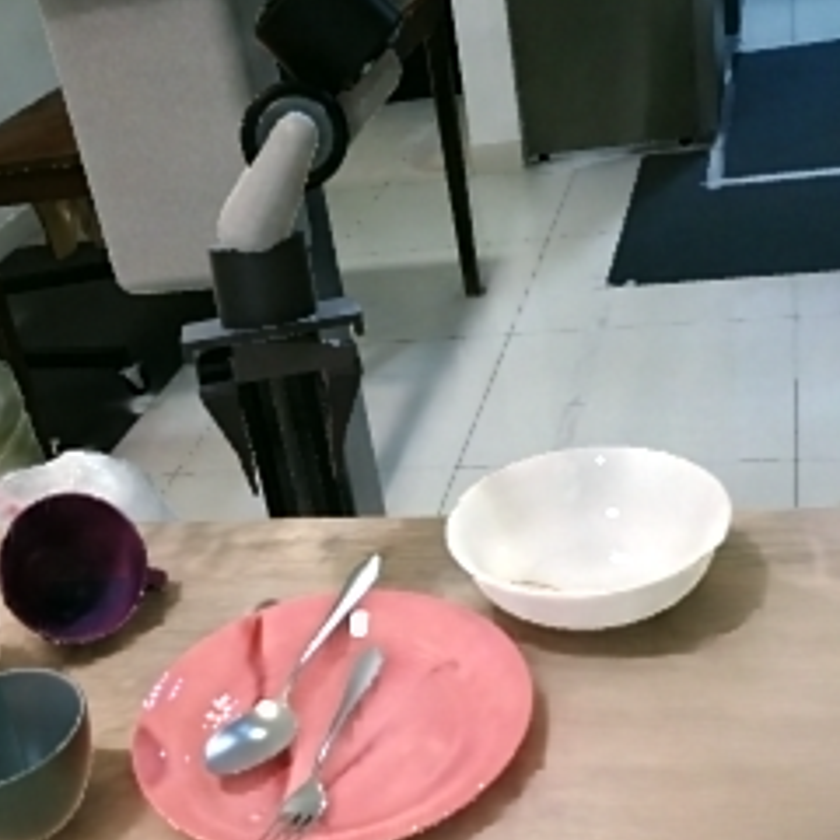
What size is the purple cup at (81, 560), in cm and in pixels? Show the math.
Real span: about 10.3 cm
Edges: (7, 612), (133, 525)
Span in the image = sqrt((133 - 7)^2 + (612 - 525)^2) = 153 px
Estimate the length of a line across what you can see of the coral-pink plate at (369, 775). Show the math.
Real span: about 21.9 cm
Edges: (136, 724), (527, 724)
Span in the image = 527 - 136 = 391 px
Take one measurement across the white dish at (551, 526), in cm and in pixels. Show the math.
Real span: about 15.6 cm
Edges: (448, 539), (723, 539)
Span in the image = 723 - 448 = 275 px
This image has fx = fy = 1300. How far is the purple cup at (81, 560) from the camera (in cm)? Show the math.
Distance = focal length * real span / span in the image = 1300 * 10.3 / 153 = 87.5 cm
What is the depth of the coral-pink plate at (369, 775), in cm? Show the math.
Distance = focal length * real span / span in the image = 1300 * 21.9 / 391 = 72.8 cm
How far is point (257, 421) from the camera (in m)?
1.33
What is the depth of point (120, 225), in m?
1.13
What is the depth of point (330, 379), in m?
0.72
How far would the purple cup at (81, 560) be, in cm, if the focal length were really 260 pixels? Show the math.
Distance = focal length * real span / span in the image = 260 * 10.3 / 153 = 17.5 cm
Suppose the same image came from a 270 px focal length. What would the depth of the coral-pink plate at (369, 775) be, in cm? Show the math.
Distance = focal length * real span / span in the image = 270 * 21.9 / 391 = 15.1 cm
